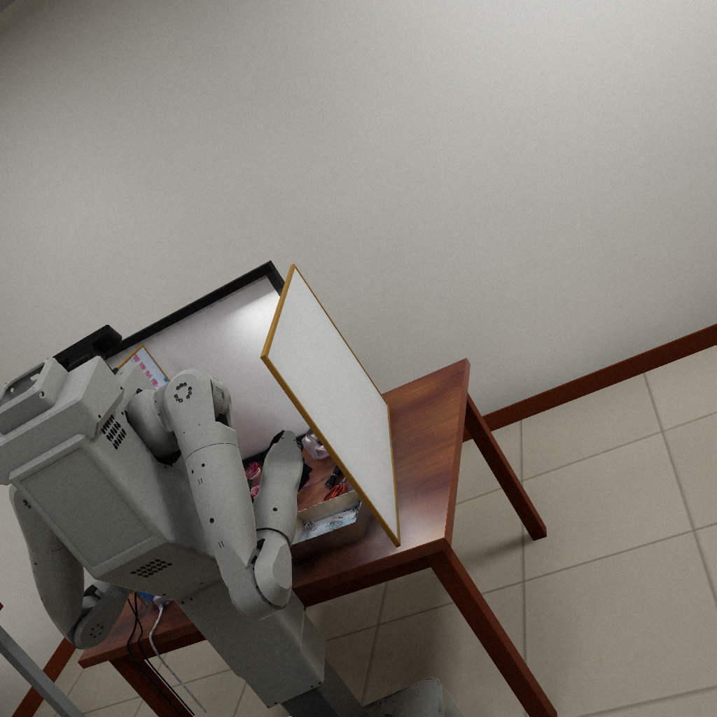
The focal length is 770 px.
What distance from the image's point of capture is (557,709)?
2.185m

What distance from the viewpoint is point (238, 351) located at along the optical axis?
270.4 cm

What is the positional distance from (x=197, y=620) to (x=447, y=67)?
226.1 centimetres

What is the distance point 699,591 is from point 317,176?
2.161 metres

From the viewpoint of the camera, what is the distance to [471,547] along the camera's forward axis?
9.944 ft

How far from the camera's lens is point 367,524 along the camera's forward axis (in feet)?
6.773

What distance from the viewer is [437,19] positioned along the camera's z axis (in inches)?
115.91

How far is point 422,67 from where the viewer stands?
3.033m

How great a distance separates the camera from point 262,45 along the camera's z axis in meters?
3.103

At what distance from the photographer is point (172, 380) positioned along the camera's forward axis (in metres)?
1.655

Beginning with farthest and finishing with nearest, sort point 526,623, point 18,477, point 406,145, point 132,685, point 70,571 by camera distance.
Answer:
point 406,145, point 526,623, point 132,685, point 70,571, point 18,477

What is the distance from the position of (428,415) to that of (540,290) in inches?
46.63

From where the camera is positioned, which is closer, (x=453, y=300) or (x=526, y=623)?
(x=526, y=623)

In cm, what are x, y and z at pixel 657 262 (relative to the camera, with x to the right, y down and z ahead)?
(125.4, -40.4, 321.6)

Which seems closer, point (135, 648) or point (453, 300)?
point (135, 648)

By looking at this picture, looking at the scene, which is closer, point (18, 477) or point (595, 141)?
point (18, 477)

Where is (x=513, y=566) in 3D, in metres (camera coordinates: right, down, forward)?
(0.567, 0.762, 2.800)

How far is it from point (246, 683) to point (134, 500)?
186.9 centimetres

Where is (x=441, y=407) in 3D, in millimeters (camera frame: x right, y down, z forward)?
(265, 158, 2445)

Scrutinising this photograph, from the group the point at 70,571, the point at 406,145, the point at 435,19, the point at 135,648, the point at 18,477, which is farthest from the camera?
the point at 406,145

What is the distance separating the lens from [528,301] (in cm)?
339.5

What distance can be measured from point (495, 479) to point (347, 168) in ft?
4.886

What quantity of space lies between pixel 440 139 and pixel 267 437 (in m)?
1.403
